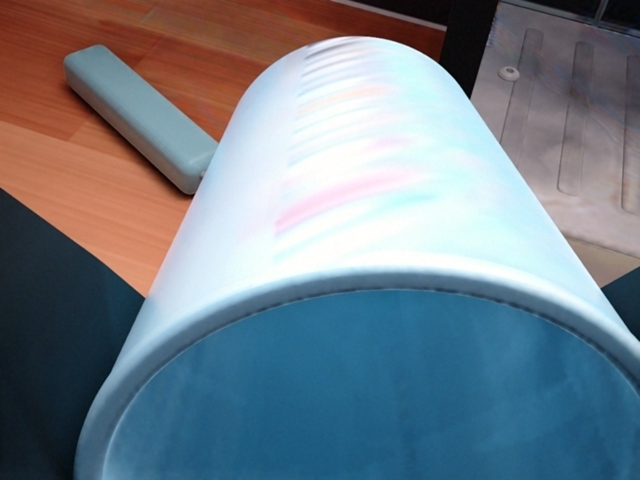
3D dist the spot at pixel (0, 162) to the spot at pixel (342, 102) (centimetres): 14.2
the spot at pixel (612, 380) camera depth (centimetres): 6.3
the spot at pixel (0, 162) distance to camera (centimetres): 19.1
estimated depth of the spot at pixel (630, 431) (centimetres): 6.1
